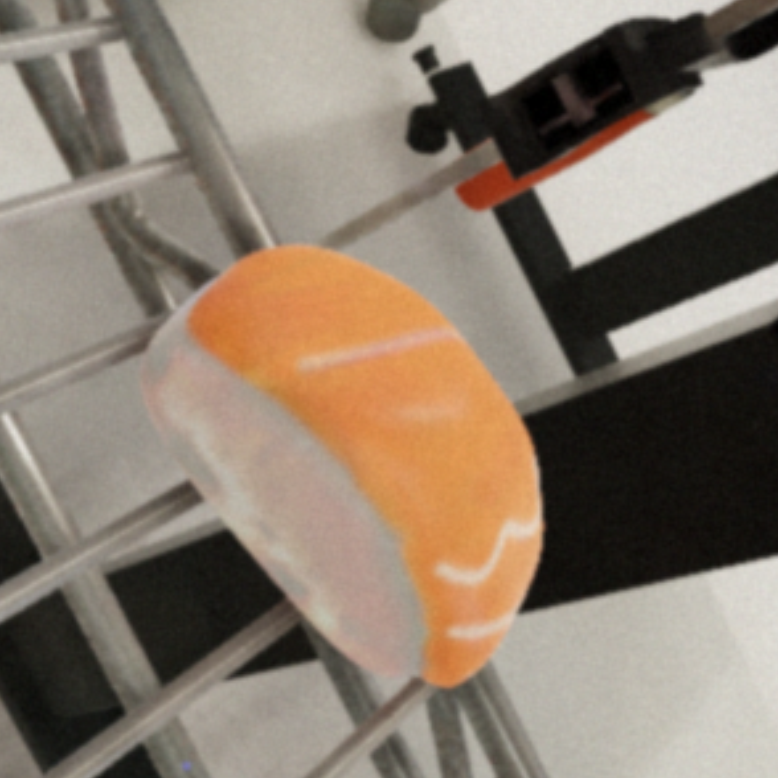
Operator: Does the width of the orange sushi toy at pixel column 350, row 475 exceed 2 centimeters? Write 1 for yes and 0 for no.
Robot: 1
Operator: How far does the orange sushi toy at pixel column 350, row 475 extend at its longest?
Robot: ~5.6 centimeters
